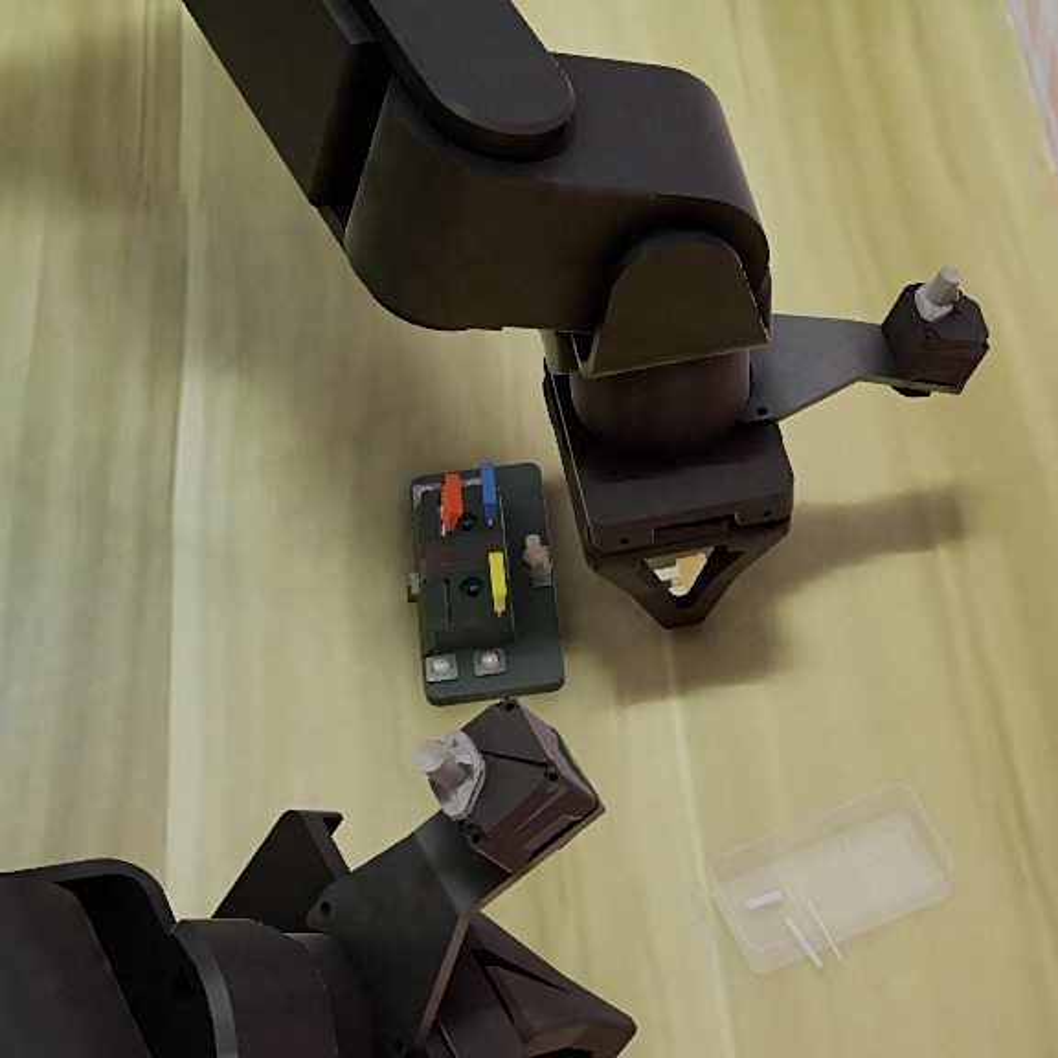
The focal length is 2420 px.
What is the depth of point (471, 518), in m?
0.85
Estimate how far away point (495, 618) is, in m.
0.82
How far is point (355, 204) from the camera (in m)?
0.69
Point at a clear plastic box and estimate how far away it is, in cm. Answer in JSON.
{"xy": [864, 840], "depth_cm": 78.3}
